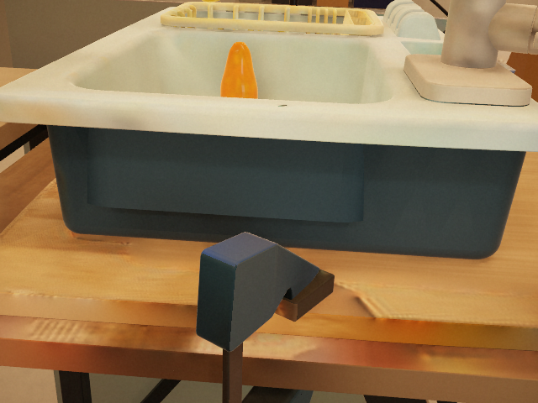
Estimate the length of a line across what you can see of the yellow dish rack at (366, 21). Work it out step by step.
Real span ≈ 18.0 cm
Edge pixels: (164, 13), (382, 23)
Apparent span = √((382 - 164)² + (23 - 13)²) = 218 px
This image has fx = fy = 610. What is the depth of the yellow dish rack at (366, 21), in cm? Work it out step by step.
Depth = focal length × real span / apparent span = 610 × 18.0 / 218 = 50.4 cm
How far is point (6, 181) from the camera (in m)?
0.425
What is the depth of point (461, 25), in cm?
32.2
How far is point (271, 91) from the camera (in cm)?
48.6
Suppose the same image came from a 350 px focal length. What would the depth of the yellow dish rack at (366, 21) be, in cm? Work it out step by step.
Depth = focal length × real span / apparent span = 350 × 18.0 / 218 = 28.9 cm
